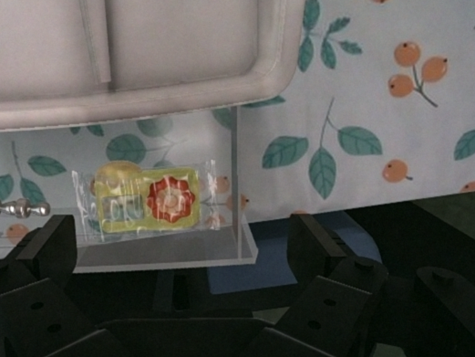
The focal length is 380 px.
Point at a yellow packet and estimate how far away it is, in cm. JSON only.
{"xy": [104, 198], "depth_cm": 18.6}
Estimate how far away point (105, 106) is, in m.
0.116
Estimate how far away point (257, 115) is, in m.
0.331
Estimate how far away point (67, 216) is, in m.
0.138
